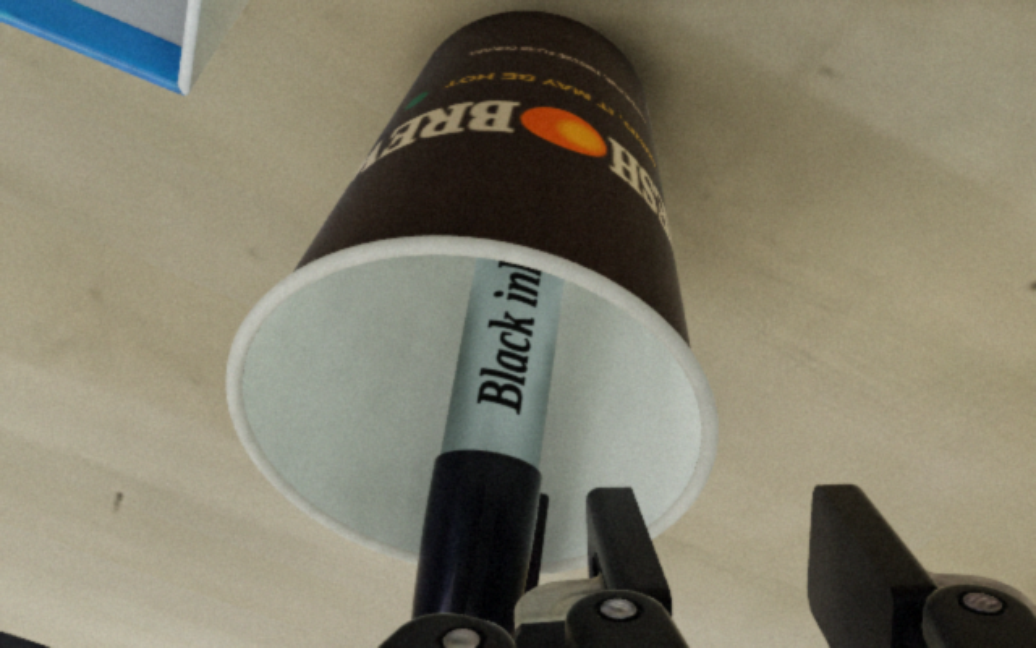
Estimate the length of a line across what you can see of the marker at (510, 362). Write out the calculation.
True size ≈ 2.0 cm
Edge pixels: (458, 354), (551, 370)
Apparent size = sqrt((551 - 458)^2 + (370 - 354)^2) = 94 px
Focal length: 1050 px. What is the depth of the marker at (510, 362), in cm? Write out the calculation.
Distance from the camera = focal length * true size / apparent size = 1050 * 2.0 / 94 = 22.3 cm
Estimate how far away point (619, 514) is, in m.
0.15
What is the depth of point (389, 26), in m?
0.26
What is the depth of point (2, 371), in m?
0.36
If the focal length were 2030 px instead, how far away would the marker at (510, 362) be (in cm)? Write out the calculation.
Distance from the camera = focal length * true size / apparent size = 2030 * 2.0 / 94 = 43.2 cm
